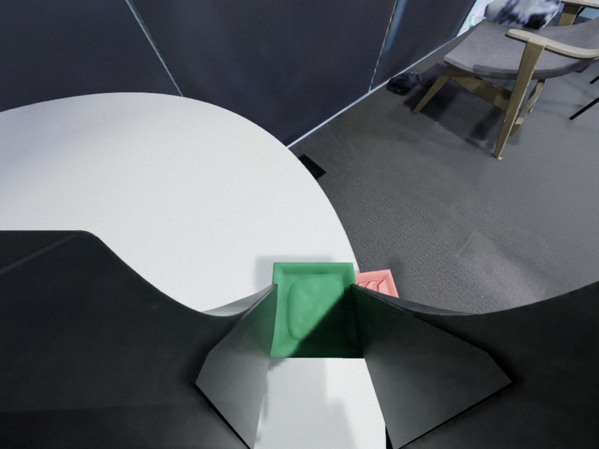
Q: Report the depth value at the green block located at <327, 321>. Measure in metres. Just the number.
A: 0.105
Q: What's the camera's distance to the armchair located at <505, 57> (metres)? Just the number.
A: 1.103
Q: Estimate the real-world distance between the spot at pixel <167, 236> and the green block located at <327, 321>. Measure in metres. Just the number.
A: 0.263
Q: Estimate depth: the spot at pixel <254, 306>. Measure in metres. Just the number.
A: 0.064
Q: From the viewpoint of this shot, is the spot at pixel <167, 236> under 0.1 metres away? Return a boolean.
A: false
Q: depth from camera for the spot at pixel <485, 76>
Measure in metres. Just the number.
A: 1.076
Q: Give me the range from the camera to the spot at pixel <158, 11>. Measure in metres. Just the number.
A: 0.531
Q: does the camera sit more than 0.6 metres from the spot at pixel <250, 230>
Return a boolean.
A: false
